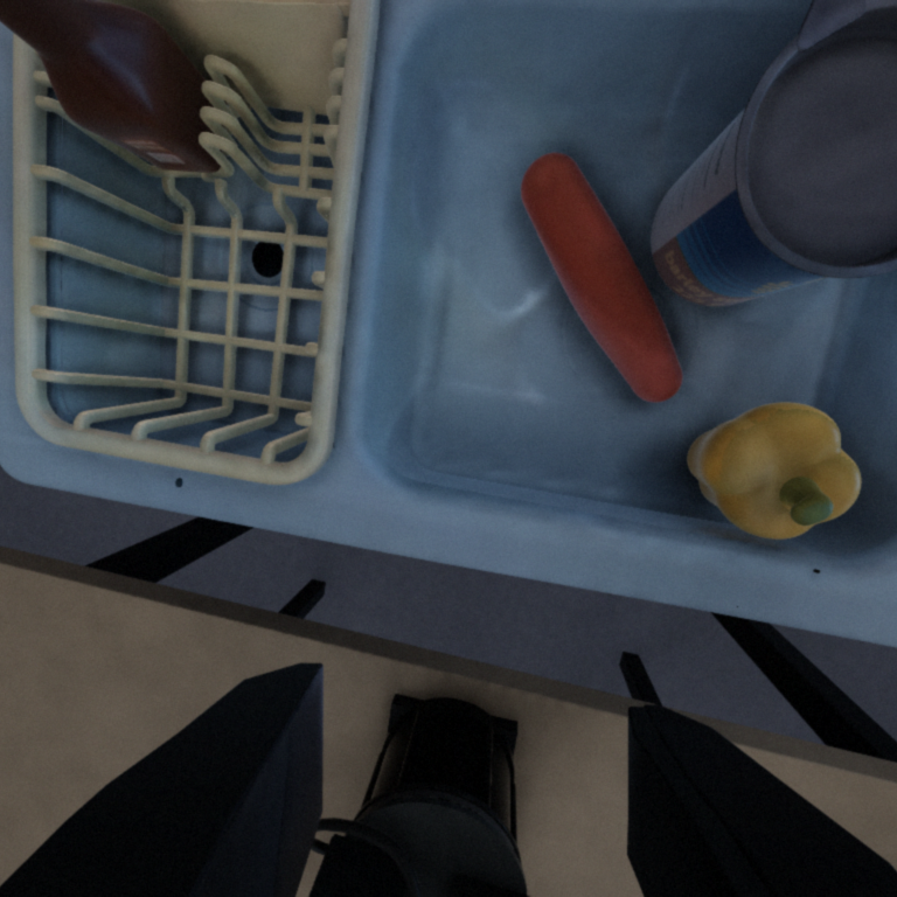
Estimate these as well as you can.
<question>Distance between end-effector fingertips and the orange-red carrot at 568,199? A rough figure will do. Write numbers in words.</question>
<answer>nineteen centimetres</answer>
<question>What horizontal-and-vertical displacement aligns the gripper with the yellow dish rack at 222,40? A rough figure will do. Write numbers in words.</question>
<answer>left nine centimetres and up twenty centimetres</answer>
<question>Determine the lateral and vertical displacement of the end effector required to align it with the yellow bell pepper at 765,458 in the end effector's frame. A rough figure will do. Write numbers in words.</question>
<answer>right eleven centimetres and up five centimetres</answer>
